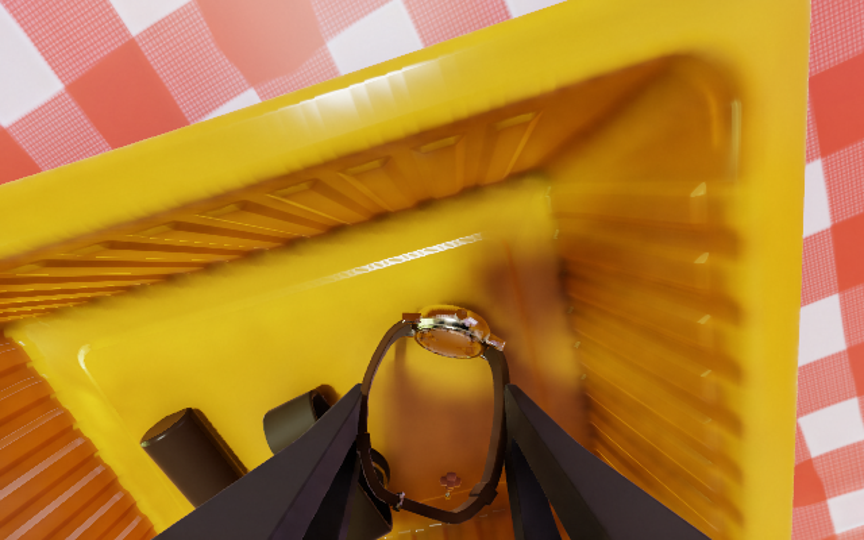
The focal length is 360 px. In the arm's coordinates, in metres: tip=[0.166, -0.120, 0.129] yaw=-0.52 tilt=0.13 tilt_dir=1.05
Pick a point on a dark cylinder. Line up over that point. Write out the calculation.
Dark cylinder: pixel (204, 473)
Going straight down, the gripper lands at: (435, 352)
Error right in the image ≈ -0.086 m
Error up in the image ≈ -0.049 m
Image right, in the arm's axes = (cos(yaw), sin(yaw)) = (cos(-0.52), sin(-0.52)) = (0.868, -0.497)
Image up, in the arm's axes = (-sin(yaw), cos(yaw)) = (0.497, 0.868)
Move = error right × image right + error up × image up = -0.086 × (0.868, -0.497) + (-0.049) × (0.497, 0.868) = (-0.099, 0.000) m
New position = tip + move = (0.166, -0.120) + (-0.099, 0.000) = (0.067, -0.120) m
Length of the move = √((-0.099)² + 0.000²) = 0.099 m
Already lined up (within 0.02 m)? 0.099 ≥ 0.02, so no
